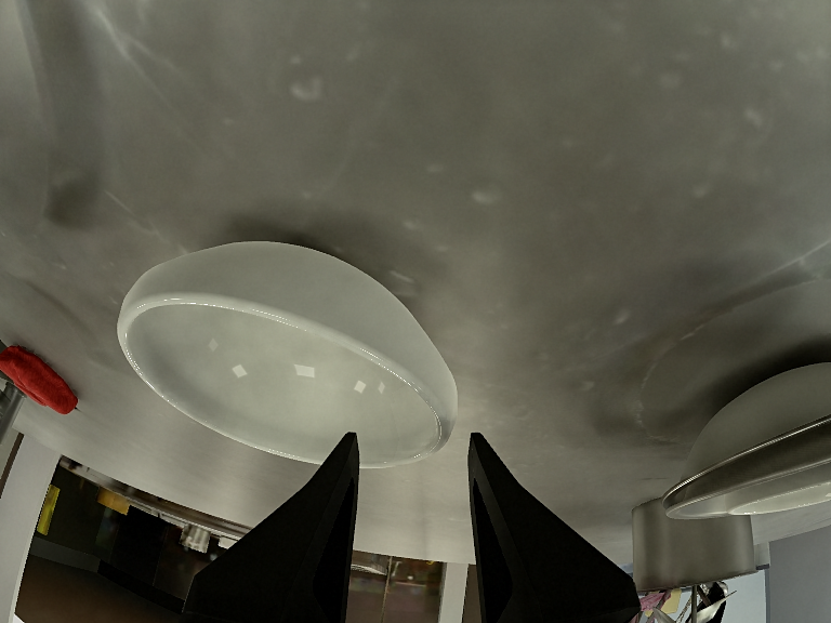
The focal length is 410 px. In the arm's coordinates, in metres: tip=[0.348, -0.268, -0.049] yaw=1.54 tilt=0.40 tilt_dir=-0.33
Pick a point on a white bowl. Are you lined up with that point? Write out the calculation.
White bowl: at (360, 360)
Spot straight below the gripper: (423, 372)
Error right in the picture ≈ -0.029 m
Error up in the picture ≈ -0.023 m (measured in the arm's xy plane; from this camera angle, the point appears above the landing spot)
Picture right, in the arm's axes = (cos(yaw), sin(yaw)) = (cos(1.54), sin(1.54)) = (0.031, 1.000)
Picture up, in the arm's axes = (-sin(yaw), cos(yaw)) = (-1.000, 0.031)
Move = error right · picture right + error up · picture up = -0.029 · (0.031, 1.000) + (-0.023) · (-1.000, 0.031) = (0.022, -0.030) m
Goal = tip + move = (0.348, -0.268) + (0.022, -0.030) = (0.370, -0.298) m
Length of the move = √(0.022² + (-0.030)²) = 0.037 m
Lined up (within 0.02 m)? 0.037 ≥ 0.02, so no
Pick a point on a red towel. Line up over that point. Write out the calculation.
Red towel: at (42, 380)
Spot straight below the gripper: (423, 372)
Error right in the picture ≈ -0.400 m
Error up in the picture ≈ -0.155 m
Picture right, in the arm's axes = (cos(yaw), sin(yaw)) = (cos(1.54), sin(1.54)) = (0.031, 1.000)
Picture up, in the arm's axes = (-sin(yaw), cos(yaw)) = (-1.000, 0.031)
Move = error right · picture right + error up · picture up = -0.400 · (0.031, 1.000) + (-0.155) · (-1.000, 0.031) = (0.143, -0.405) m
Goal = tip + move = (0.348, -0.268) + (0.143, -0.405) = (0.491, -0.673) m
Length of the move = √(0.143² + (-0.405)²) = 0.430 m
Lined up already (within 0.02 m)? 0.430 ≥ 0.02, so no
